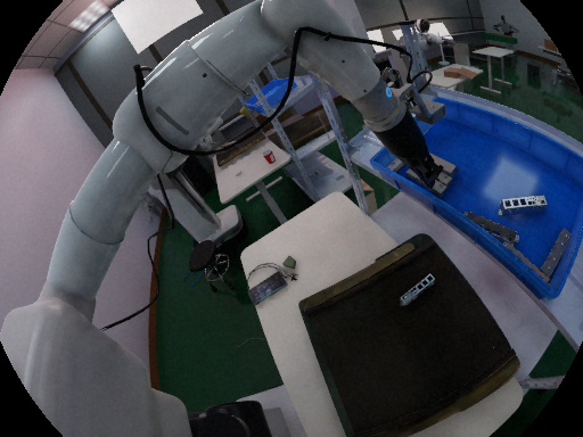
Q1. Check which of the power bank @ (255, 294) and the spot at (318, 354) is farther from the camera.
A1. The power bank @ (255, 294)

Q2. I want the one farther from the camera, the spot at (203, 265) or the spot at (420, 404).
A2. The spot at (203, 265)

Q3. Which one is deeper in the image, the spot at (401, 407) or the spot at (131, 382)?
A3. The spot at (401, 407)

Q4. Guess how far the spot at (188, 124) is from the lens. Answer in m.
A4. 0.186 metres

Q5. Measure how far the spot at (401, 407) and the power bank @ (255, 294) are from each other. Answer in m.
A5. 0.676 metres

